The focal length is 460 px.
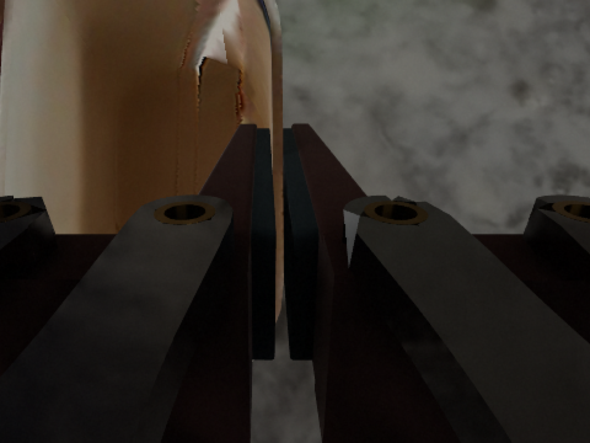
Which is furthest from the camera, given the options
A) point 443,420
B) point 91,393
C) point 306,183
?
point 306,183

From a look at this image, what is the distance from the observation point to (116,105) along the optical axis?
163 millimetres

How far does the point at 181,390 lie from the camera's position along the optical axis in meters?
0.047

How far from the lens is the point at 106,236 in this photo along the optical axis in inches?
1.94

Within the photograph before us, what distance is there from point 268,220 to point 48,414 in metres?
0.039

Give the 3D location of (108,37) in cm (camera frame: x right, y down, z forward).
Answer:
(-5.4, -5.4, 13.1)

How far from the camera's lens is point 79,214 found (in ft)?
0.397

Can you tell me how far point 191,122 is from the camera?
16.7 centimetres

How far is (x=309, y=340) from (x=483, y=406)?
39 millimetres

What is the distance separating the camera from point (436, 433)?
0.167 ft

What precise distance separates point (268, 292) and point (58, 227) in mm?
72

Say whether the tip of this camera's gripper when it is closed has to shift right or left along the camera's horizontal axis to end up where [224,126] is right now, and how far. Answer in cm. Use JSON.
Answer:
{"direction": "left", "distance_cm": 2.1}

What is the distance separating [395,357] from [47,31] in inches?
4.17

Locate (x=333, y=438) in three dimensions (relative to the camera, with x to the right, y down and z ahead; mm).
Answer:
(4, 24, 51)

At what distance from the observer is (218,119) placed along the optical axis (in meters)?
0.168

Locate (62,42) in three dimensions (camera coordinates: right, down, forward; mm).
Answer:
(-59, -45, 113)

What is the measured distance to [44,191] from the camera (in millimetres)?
99

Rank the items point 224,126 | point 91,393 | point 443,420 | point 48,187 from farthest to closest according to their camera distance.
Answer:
point 224,126
point 48,187
point 443,420
point 91,393

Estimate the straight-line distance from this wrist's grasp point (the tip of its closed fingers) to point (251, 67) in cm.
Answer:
4.4

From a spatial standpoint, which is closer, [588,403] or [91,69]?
[588,403]

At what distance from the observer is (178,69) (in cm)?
17.0

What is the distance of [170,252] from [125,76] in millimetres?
141

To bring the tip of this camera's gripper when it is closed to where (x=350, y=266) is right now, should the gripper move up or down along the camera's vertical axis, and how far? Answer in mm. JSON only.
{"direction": "down", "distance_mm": 16}

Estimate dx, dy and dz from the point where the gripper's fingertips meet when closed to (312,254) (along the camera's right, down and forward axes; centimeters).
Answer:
(0.7, 1.6, -5.5)

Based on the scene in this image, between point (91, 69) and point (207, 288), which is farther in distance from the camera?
point (91, 69)

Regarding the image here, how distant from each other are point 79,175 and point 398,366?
0.106 m
